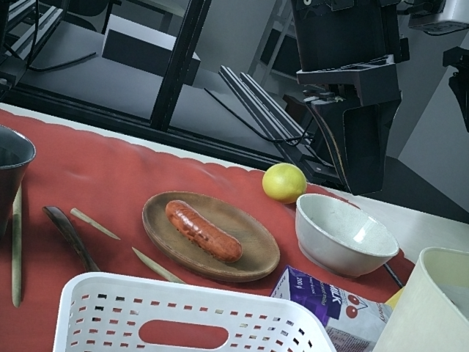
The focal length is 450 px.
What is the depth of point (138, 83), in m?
0.99
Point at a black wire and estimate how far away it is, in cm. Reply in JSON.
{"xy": [245, 122], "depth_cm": 101.5}
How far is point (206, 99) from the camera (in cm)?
109.7
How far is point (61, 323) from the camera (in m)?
0.20
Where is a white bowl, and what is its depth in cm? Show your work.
Location: (330, 243)
Endpoints: (296, 216), (386, 261)
Apparent size = sqrt((386 - 296)^2 + (261 - 216)^2) = 101 px
Actual size: about 10.9 cm
Depth = focal length * actual size / apparent size = 450 * 10.9 / 101 = 48.6 cm
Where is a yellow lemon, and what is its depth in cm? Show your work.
Location: (280, 188)
Endpoints: (276, 200), (293, 165)
Apparent size = sqrt((293 - 276)^2 + (200 - 165)^2) = 39 px
Actual size: about 5.4 cm
Depth = focal length * actual size / apparent size = 450 * 5.4 / 39 = 62.3 cm
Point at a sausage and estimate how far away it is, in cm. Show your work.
Location: (191, 223)
Endpoints: (166, 206), (239, 258)
Apparent size = sqrt((239 - 166)^2 + (258 - 206)^2) = 90 px
Actual size: about 9.2 cm
Depth = focal length * actual size / apparent size = 450 * 9.2 / 90 = 46.0 cm
